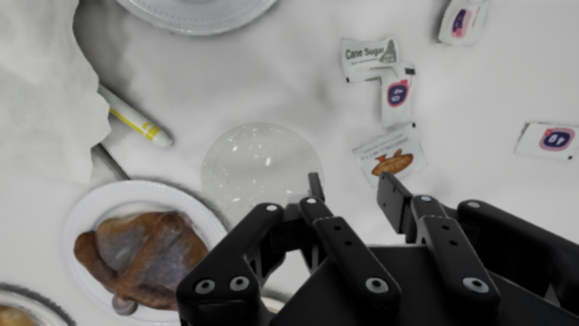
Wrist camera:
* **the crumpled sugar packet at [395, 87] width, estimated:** 2.7cm
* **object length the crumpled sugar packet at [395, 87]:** 5.3cm
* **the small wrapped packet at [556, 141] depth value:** 25.9cm
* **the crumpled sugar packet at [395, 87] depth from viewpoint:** 23.6cm
